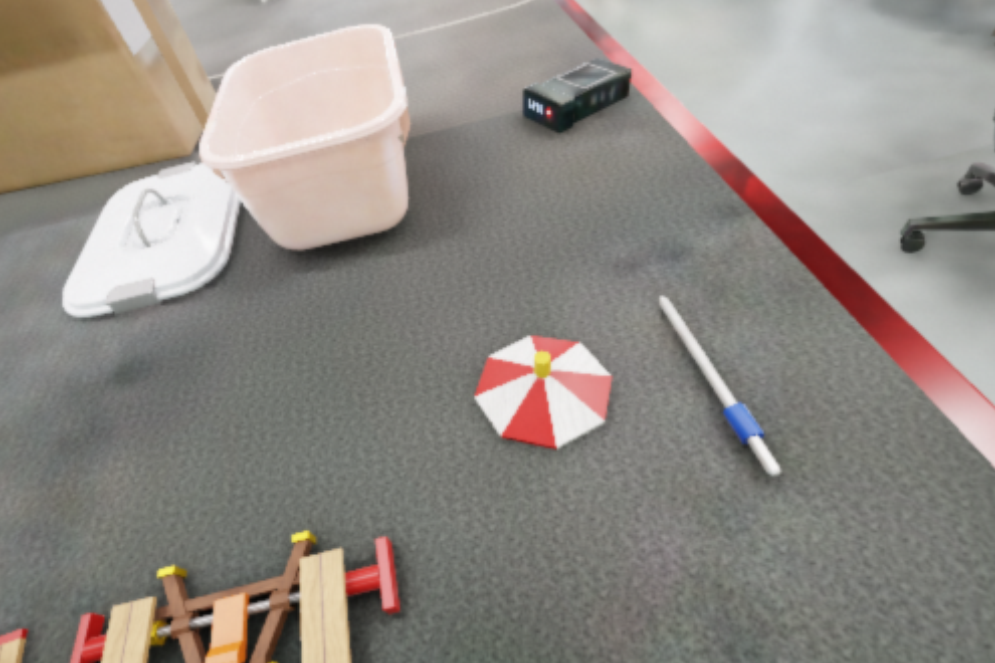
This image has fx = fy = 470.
(1) need width of the pink plastic box located at (296, 103)
Say it as you would aloud.
Solution: two hundred fourteen millimetres
(2) how far away is the bench located at (129, 653) from the white lid located at (163, 254)
Say it as you would aloud.
Solution: four hundred seventy-nine millimetres
(3) Pick the farther one: the pink plastic box located at (296, 103) or the pole.
Solution: the pink plastic box
